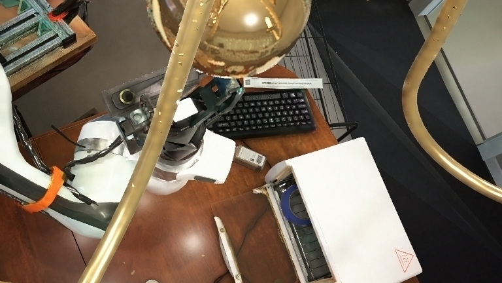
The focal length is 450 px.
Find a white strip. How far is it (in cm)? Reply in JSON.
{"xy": [267, 82], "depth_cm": 134.3}
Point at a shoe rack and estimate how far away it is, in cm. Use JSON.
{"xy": [344, 124], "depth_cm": 178.4}
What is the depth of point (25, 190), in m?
0.547
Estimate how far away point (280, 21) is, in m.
0.291
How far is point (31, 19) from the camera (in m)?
1.117
